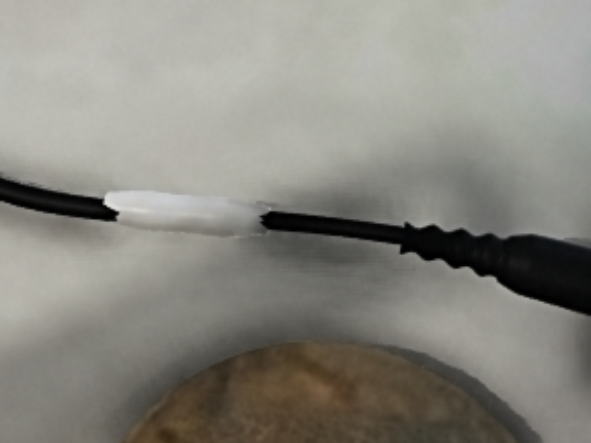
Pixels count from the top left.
Depth check: is pixel (x=401, y=5) in front of pixel (x=255, y=413) from the camera's point of view? Return a boolean.
False
Estimate depth: pixel (x=386, y=218). [mm] Number only.
252
Could you estimate how far pixel (x=333, y=329) is from the camera? [mm] Number only.
243
